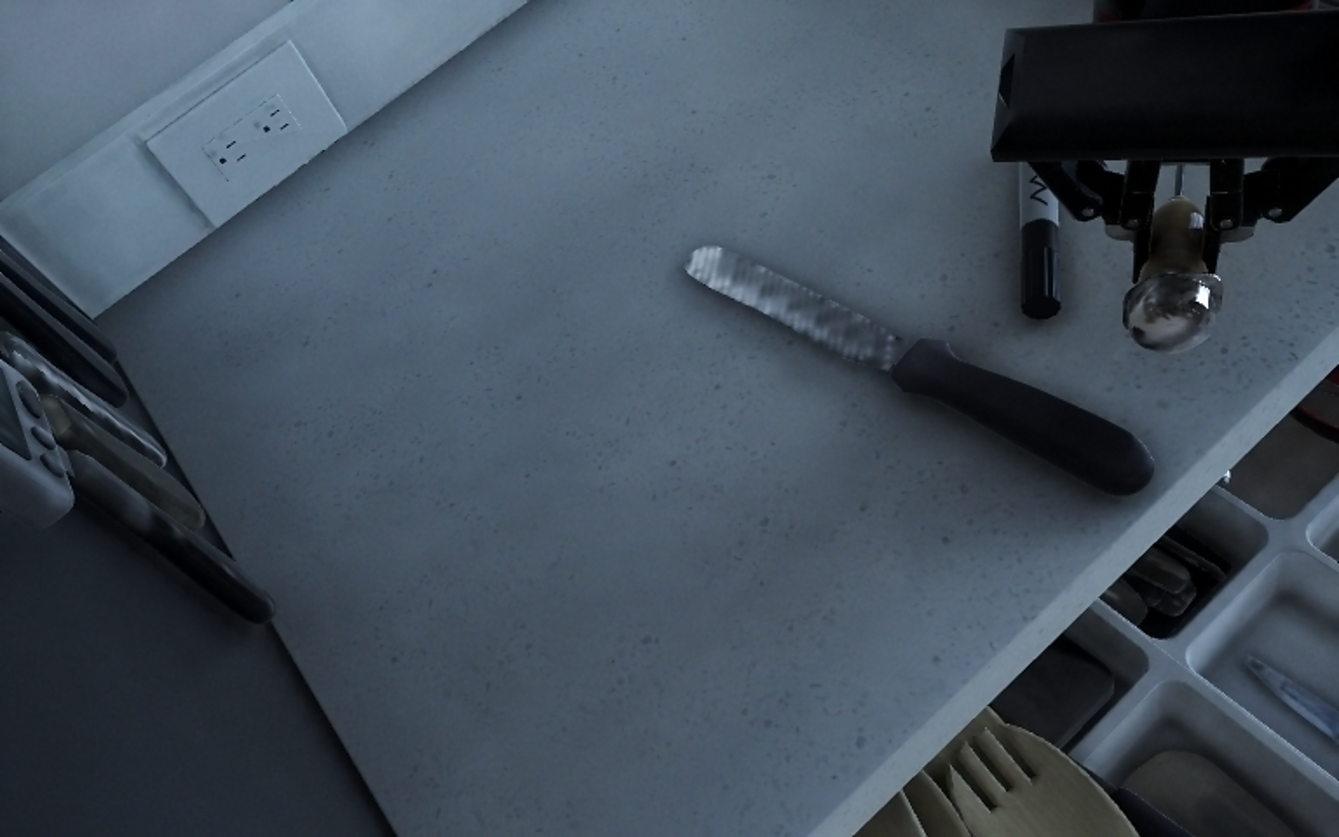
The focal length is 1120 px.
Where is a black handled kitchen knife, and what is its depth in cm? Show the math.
Pixel: (926, 372)
Opposite edges: (906, 393), (934, 338)
Size in pixels = √((934 - 906)² + (393 - 338)²) = 62 px
True size ≈ 3.2 cm
Distance from the camera = focal length · true size / size in pixels = 1120 · 3.2 / 62 = 57.8 cm
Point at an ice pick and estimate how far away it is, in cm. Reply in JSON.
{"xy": [1182, 297], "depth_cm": 46.6}
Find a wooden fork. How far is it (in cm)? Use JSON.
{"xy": [1076, 799], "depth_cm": 53.0}
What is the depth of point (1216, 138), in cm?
33.0
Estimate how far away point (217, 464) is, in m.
0.690
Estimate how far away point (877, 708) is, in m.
0.482
